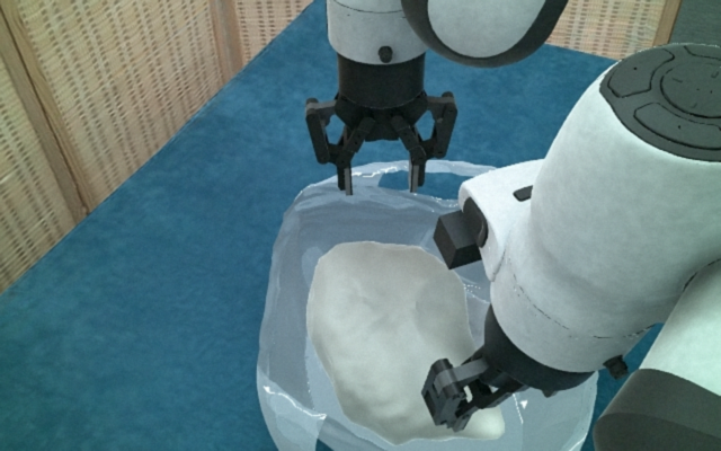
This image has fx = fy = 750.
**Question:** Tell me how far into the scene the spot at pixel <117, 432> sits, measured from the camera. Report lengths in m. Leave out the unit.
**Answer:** 0.729

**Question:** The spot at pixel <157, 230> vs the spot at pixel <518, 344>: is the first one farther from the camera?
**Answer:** Yep

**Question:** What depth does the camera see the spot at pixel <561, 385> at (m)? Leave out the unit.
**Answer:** 0.441

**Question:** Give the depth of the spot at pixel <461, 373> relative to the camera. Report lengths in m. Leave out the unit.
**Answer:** 0.471

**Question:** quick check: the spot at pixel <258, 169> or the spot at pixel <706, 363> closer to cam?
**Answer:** spot at pixel <706, 363>

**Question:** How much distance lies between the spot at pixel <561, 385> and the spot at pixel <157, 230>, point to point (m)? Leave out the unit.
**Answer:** 0.609

